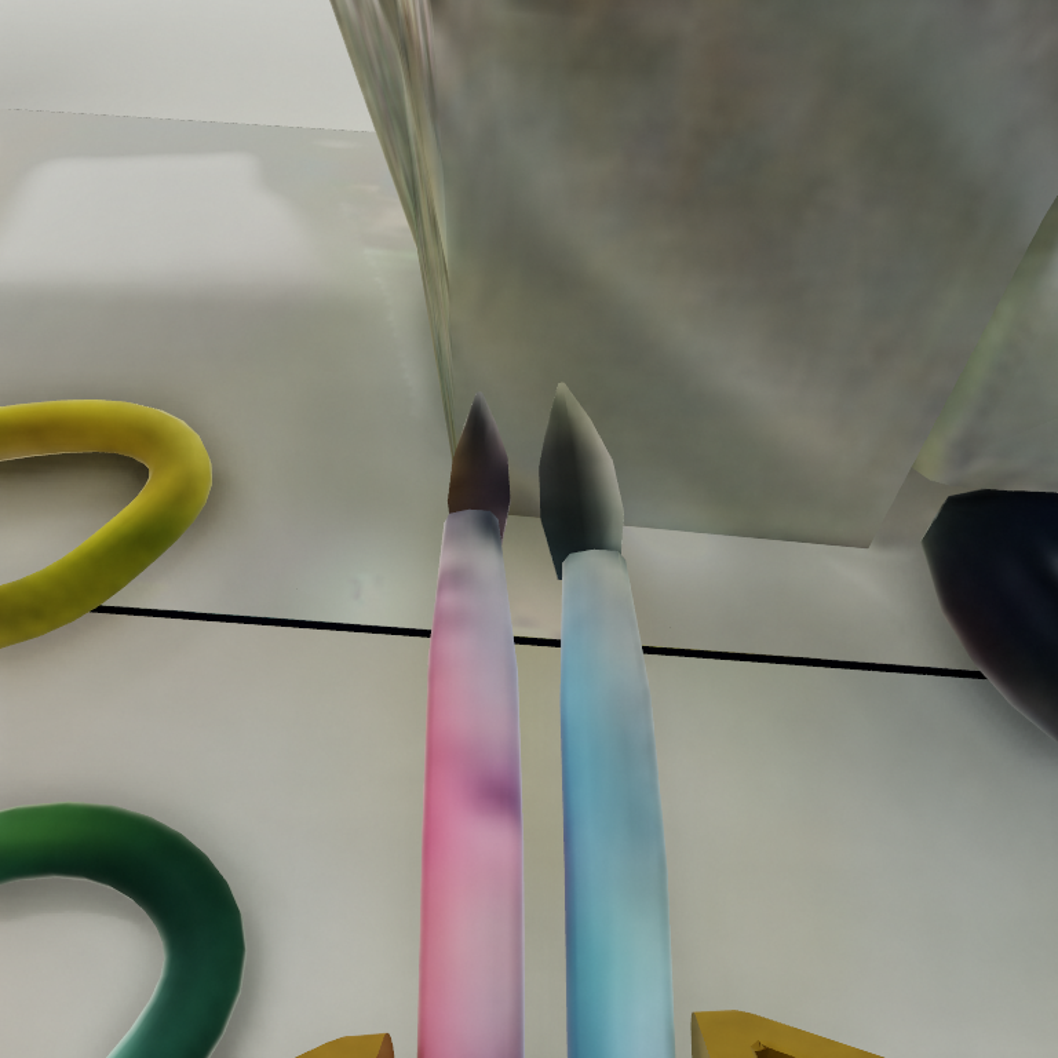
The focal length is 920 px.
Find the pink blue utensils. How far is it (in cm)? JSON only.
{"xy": [609, 734], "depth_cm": 9.9}
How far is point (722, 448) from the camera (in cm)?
17.1
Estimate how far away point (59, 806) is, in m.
0.142
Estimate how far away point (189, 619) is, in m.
0.176
